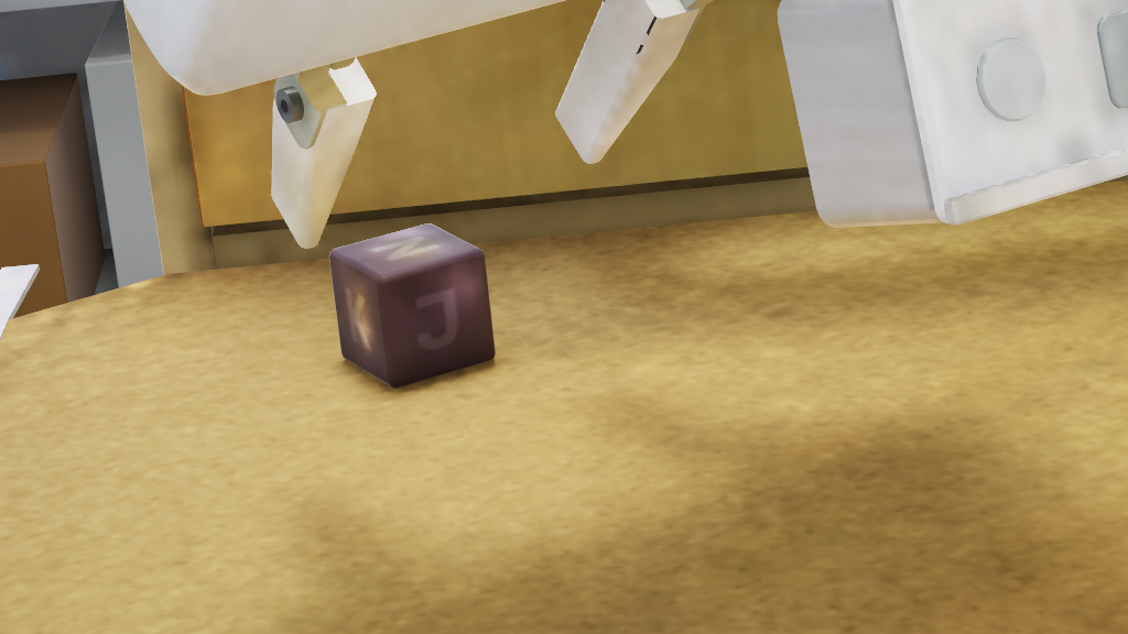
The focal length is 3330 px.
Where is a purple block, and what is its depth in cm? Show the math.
Pixel: (440, 326)
Endpoints: (337, 315), (489, 296)
Size in pixels = sqrt((489 - 337)**2 + (315 - 296)**2) = 153 px
Actual size ~ 4.2 cm
Distance from the camera = focal length * actual size / size in pixels = 3330 * 4.2 / 153 = 91.4 cm
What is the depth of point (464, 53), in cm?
95.7
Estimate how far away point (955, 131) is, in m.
0.614
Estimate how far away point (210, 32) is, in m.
0.673
